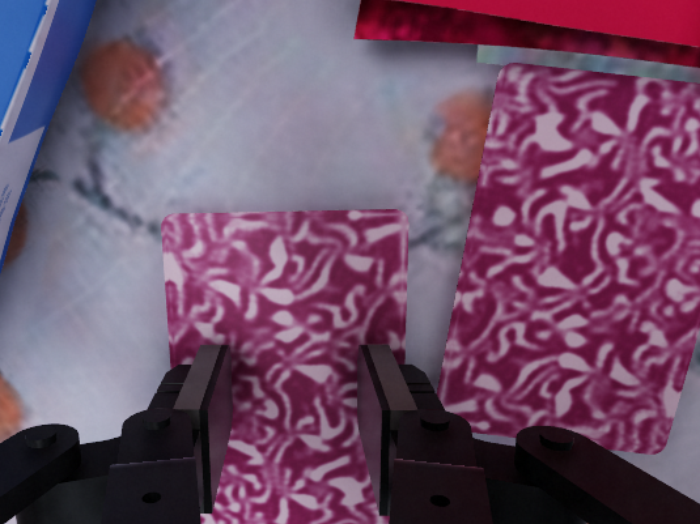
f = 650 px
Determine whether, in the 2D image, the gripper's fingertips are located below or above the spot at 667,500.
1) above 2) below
1
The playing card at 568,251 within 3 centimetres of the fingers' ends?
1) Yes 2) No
2
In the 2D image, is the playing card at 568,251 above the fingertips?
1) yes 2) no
1
